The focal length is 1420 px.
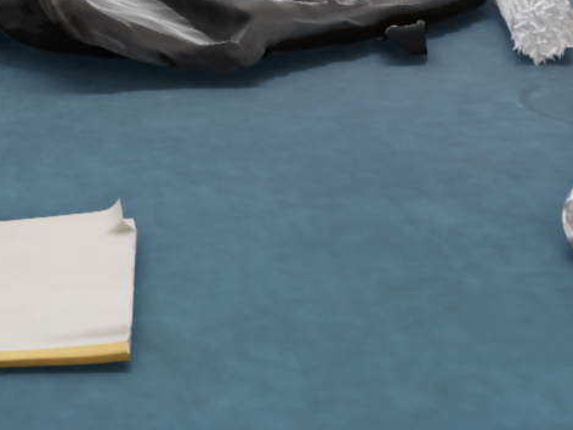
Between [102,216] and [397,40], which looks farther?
[397,40]

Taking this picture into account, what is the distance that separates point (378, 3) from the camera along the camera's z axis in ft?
3.785

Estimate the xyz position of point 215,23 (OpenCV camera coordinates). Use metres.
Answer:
(-0.056, -0.151, 1.130)

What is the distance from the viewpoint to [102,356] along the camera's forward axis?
74.0cm

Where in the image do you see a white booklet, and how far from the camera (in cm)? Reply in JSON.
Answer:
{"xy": [71, 269], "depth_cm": 81.7}

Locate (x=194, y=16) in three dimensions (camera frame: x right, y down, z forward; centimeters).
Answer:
(-7.4, -16.1, 115.8)

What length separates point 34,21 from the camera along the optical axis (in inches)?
42.63

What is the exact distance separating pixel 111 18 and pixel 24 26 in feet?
0.248

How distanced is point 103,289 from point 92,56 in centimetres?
33.7

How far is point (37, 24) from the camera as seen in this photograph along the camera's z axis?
1.083 meters

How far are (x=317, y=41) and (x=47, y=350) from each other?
44.4cm

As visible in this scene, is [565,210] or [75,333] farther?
[565,210]

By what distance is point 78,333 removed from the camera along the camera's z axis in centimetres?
75.5

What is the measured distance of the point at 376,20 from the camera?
1.135 m

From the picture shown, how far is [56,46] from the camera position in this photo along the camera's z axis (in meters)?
1.087

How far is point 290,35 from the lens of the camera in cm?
109.4
